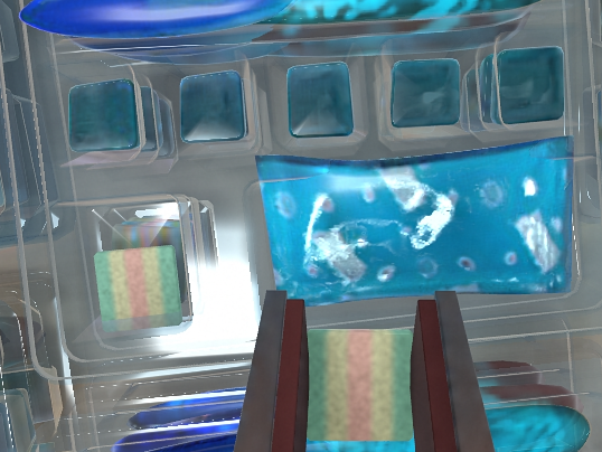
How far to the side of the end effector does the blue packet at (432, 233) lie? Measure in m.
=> right: 0.019 m
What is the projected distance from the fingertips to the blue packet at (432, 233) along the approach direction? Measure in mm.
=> 41 mm
